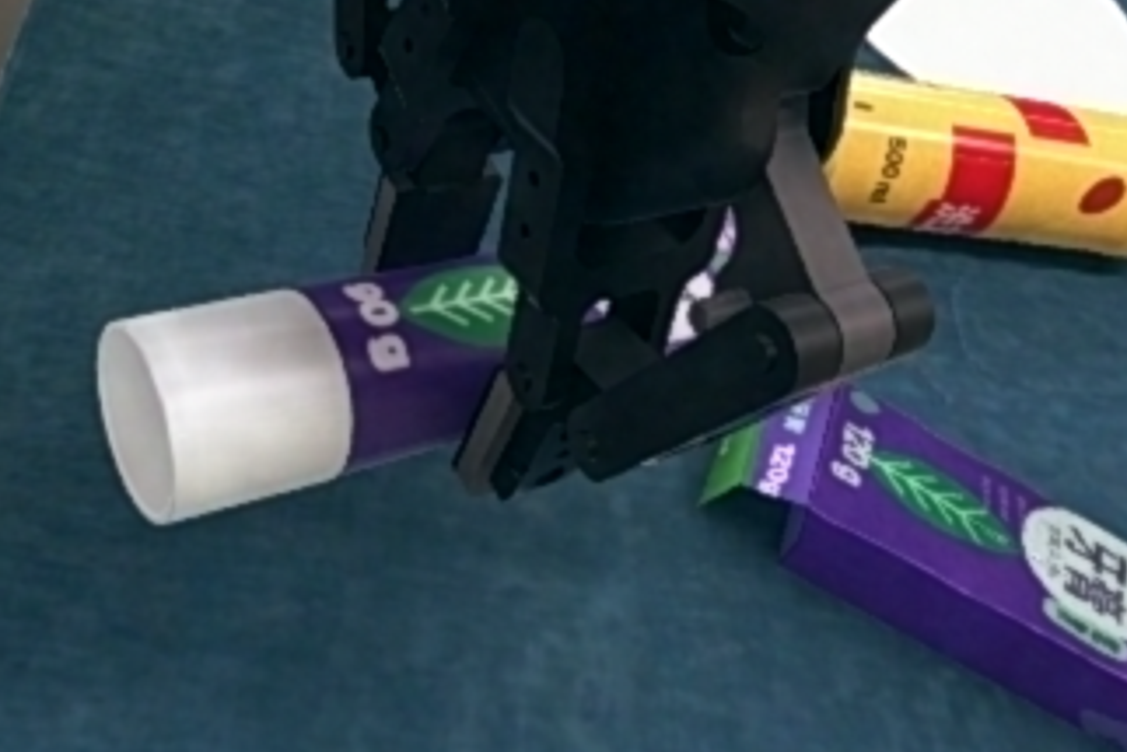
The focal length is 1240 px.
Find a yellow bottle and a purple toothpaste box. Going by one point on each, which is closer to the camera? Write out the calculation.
Yellow bottle: pixel (936, 131), depth ≈ 49.0 cm
Purple toothpaste box: pixel (890, 550), depth ≈ 38.7 cm
Comparison: 38.7 < 49.0
Closer: purple toothpaste box
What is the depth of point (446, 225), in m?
0.240
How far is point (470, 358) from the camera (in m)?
0.224
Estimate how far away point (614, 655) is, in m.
0.375
